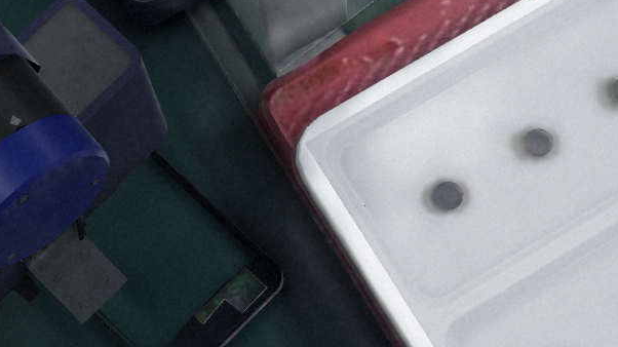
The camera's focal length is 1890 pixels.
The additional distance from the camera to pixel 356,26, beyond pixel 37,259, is 136mm.
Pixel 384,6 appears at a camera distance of 940mm.
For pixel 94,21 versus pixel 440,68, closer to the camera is pixel 94,21.
